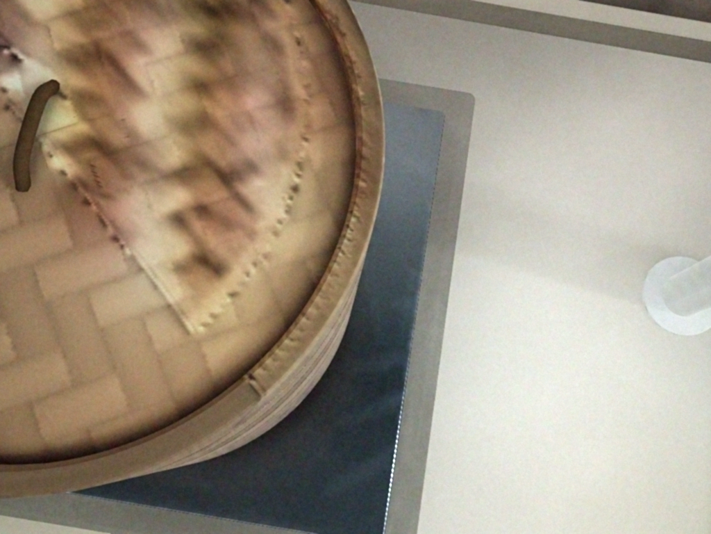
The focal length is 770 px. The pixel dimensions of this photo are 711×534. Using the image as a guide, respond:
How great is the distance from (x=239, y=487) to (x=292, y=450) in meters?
0.041

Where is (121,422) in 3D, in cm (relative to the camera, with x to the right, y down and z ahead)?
(-8.7, 5.8, 28.6)

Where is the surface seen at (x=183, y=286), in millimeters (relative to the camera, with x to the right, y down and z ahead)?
(-66, 7, 294)

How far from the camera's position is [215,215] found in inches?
11.80

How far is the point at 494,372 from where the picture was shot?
1.739 feet

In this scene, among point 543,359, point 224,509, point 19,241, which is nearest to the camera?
point 19,241

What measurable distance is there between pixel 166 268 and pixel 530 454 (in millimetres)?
319

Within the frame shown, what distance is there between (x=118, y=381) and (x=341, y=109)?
14.0 cm

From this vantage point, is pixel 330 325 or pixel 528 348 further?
pixel 528 348

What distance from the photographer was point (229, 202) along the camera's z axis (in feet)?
0.990

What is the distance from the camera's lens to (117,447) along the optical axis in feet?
0.900

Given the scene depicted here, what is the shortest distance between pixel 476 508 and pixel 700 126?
1.079 ft

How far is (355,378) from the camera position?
20.48 inches

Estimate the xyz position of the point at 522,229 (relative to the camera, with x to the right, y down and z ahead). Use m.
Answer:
(0.121, -0.027, 0.556)

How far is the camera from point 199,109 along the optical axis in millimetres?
309

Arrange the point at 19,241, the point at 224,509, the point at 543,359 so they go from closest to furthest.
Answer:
1. the point at 19,241
2. the point at 224,509
3. the point at 543,359

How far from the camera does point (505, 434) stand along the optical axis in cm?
52.0

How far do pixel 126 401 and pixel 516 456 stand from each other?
1.020ft

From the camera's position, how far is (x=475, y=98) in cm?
57.9

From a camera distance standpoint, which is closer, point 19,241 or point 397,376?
point 19,241

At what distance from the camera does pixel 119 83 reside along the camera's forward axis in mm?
309

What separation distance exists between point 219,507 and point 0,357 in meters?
0.249

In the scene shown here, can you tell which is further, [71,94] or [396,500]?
[396,500]
